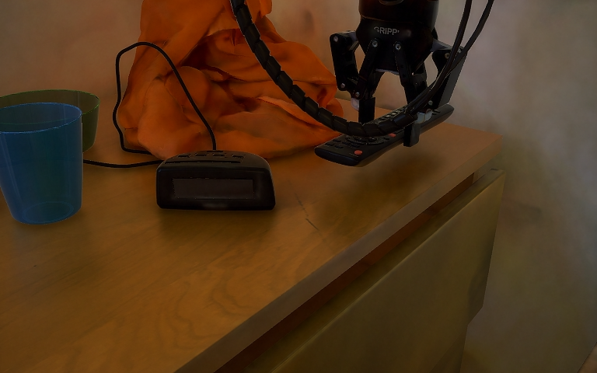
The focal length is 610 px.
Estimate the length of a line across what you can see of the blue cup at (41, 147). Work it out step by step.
True size ≈ 10.6 cm
Edge pixels: (41, 102), (41, 224)
Size in the image = 224 - 102 = 122 px
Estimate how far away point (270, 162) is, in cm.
63.5
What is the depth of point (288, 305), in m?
0.43
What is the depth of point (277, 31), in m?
0.97
